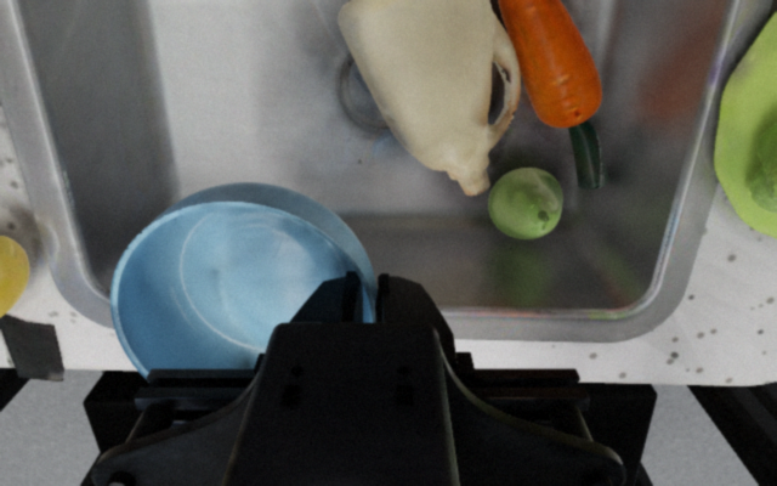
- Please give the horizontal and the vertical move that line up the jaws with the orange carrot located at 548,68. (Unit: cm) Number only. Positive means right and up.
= (7.0, 5.6)
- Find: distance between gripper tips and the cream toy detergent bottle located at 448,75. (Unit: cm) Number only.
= 10.4
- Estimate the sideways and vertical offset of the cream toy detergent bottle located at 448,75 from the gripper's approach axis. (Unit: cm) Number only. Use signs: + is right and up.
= (2.9, 5.4)
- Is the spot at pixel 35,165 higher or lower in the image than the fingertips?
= higher
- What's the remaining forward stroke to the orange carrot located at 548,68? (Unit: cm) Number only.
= 9.0
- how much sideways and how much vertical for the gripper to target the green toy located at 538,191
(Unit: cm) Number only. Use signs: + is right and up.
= (7.1, 0.5)
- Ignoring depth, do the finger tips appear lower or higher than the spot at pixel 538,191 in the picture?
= lower
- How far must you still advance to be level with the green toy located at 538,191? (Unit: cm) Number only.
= 8.3
